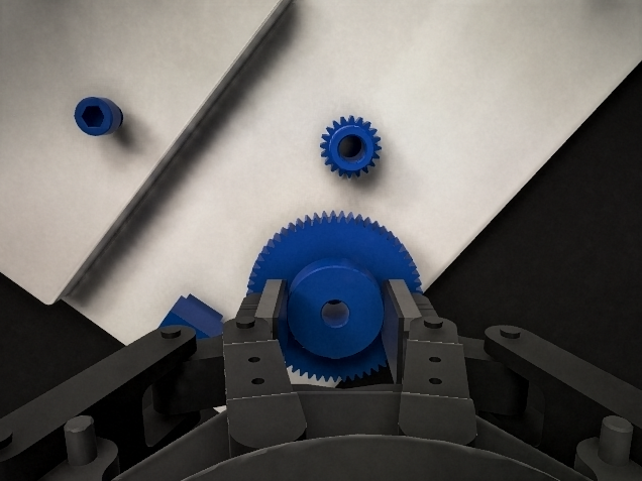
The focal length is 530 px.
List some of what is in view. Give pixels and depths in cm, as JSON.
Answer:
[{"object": "blue socket-head screw", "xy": [88, 113], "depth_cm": 17.5}, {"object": "large blue gear", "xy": [342, 343], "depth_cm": 18.0}]

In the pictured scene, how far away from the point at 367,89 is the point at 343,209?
0.152 ft

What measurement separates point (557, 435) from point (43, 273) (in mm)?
181

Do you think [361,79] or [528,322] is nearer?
[361,79]

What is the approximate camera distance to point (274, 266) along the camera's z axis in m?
0.18

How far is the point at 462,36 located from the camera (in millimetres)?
192

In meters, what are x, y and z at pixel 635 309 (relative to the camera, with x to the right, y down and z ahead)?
(0.134, 0.029, 0.224)

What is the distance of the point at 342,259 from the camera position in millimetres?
181

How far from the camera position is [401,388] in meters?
0.11

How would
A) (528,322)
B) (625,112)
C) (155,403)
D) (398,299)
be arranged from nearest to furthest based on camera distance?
(155,403)
(398,299)
(625,112)
(528,322)

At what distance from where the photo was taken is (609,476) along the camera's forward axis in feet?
0.30

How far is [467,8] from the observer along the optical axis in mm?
190

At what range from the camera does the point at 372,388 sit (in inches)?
4.37

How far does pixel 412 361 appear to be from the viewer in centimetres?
10.8

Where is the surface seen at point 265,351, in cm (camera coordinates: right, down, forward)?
(-1.2, 2.4, 11.2)

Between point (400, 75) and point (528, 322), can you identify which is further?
point (528, 322)

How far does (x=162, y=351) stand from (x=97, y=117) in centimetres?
9.4
